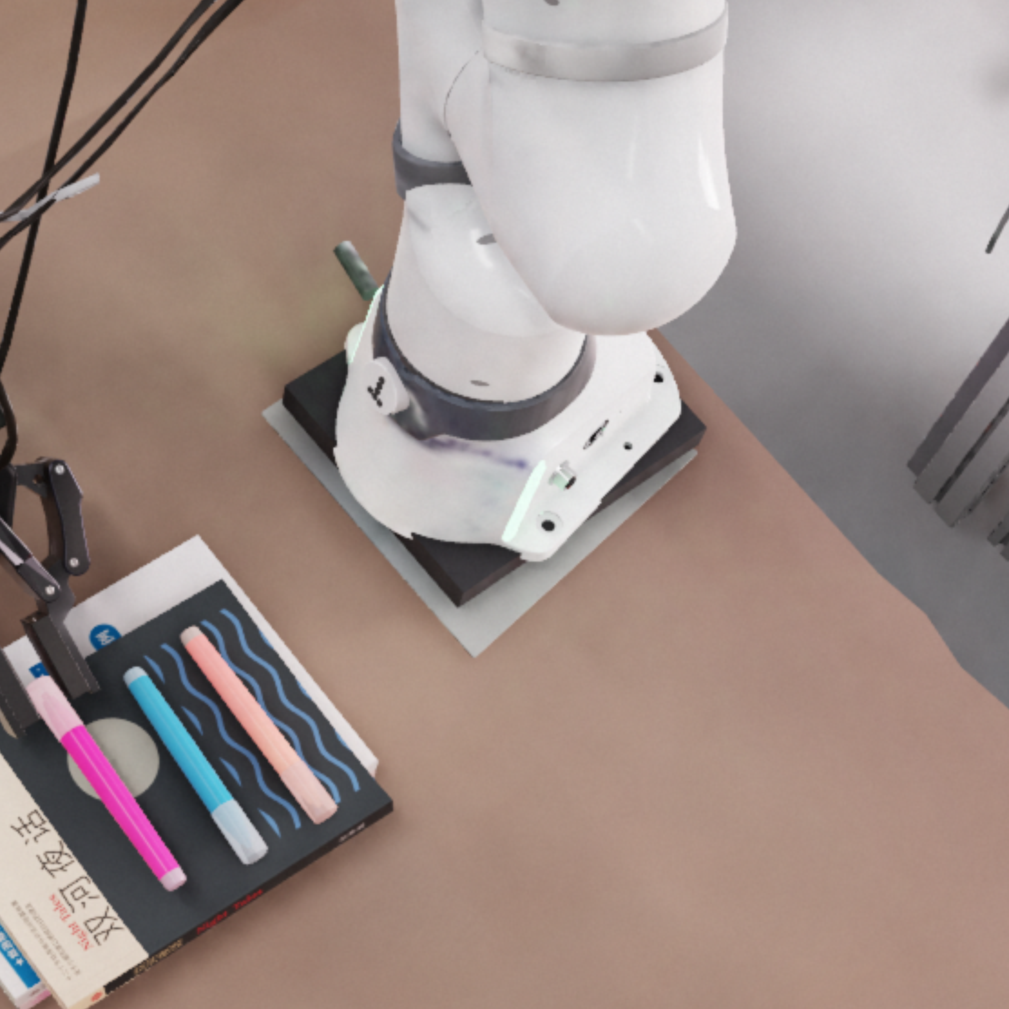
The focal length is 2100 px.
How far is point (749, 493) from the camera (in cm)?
134.3
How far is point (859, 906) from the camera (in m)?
1.253
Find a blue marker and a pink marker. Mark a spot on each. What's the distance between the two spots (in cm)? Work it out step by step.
Blue marker: at (174, 734), depth ≈ 113.4 cm
Pink marker: at (109, 778), depth ≈ 108.1 cm
Difference across the image ≈ 3.4 cm
Depth difference = 113.4 − 108.1 = 5.3 cm
Total distance = √(difference across the image² + depth difference²) = √(3.4² + 5.3²) = 6.3 cm
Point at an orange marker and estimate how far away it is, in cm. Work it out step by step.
Location: (250, 712)
Edges: (186, 629), (289, 766)
Size in pixels = √((289 − 186)² + (766 − 629)²) = 171 px
Real size ≈ 9.8 cm
Distance from the camera = focal length × real size / size in pixels = 2100 × 9.8 / 171 = 120.4 cm
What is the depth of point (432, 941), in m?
1.188
